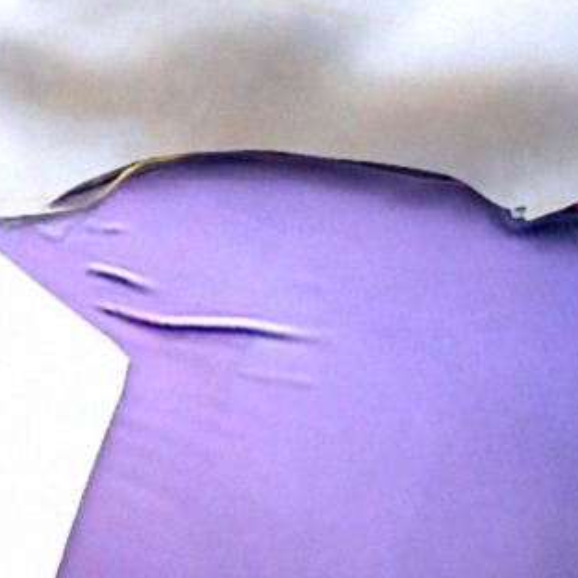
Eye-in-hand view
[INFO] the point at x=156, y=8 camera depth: 32.1 cm
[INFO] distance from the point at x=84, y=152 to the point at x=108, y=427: 17.6 cm
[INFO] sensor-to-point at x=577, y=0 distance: 28.4 cm
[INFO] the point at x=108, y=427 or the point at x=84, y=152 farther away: the point at x=84, y=152
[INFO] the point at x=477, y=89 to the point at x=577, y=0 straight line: 11.3 cm
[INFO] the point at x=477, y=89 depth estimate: 27.7 cm
